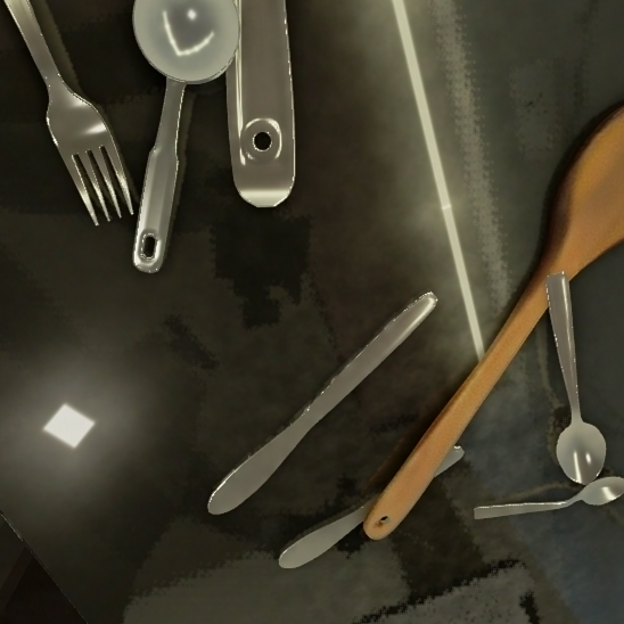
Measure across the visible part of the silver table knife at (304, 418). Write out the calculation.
Actual span ≈ 19.0 cm
Endpoints: (211, 513), (431, 292)
Apparent span = √((431 − 211)² + (513 − 292)²) = 312 px
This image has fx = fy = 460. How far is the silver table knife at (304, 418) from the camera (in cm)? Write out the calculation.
Distance = focal length × actual span / apparent span = 460 × 19.0 / 312 = 28.0 cm
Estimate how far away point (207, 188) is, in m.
0.23
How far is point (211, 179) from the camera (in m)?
0.22
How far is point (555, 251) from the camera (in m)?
0.26
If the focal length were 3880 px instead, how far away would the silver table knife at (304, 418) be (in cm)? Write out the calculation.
Distance = focal length × actual span / apparent span = 3880 × 19.0 / 312 = 236.3 cm
